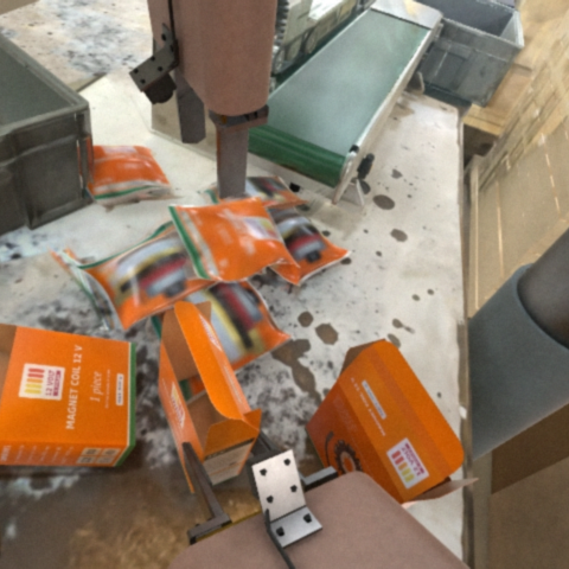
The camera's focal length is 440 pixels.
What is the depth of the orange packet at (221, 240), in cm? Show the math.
Actual size ≈ 13.4 cm
Edges: (173, 245), (280, 235)
Size in the image = sqrt((280 - 173)^2 + (245 - 235)^2) = 107 px
Distance from the camera = focal length * actual size / size in the image = 440 * 13.4 / 107 = 55.1 cm
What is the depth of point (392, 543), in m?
0.24
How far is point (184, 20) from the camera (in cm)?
29.0
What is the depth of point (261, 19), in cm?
26.4
